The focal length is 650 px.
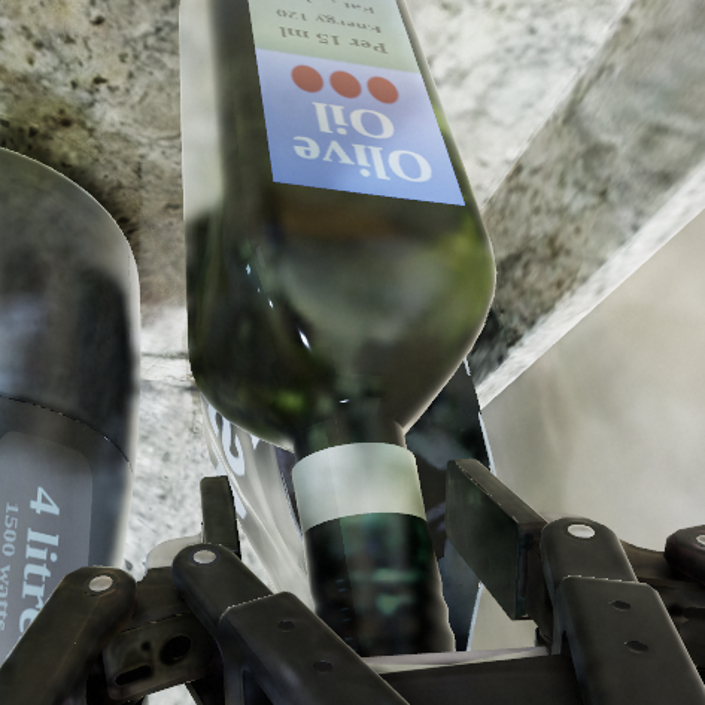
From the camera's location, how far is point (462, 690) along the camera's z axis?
88mm

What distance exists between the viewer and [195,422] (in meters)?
0.59

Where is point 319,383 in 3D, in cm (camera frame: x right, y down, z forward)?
(-1.0, 0.8, 16.2)

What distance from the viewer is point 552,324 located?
0.42 m

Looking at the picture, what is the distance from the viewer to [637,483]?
1.224 feet

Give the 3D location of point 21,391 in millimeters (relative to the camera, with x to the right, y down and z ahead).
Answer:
(-154, 18, 272)

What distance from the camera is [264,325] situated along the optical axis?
0.16 metres

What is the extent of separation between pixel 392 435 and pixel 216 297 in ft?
0.19

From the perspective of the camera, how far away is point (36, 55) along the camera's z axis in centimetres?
31.3

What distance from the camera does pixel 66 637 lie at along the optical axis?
8.8 cm

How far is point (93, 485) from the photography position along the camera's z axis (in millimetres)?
298

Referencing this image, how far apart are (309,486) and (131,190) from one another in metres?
0.31

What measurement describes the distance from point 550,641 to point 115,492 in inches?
9.86

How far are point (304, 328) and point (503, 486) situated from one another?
5.6cm
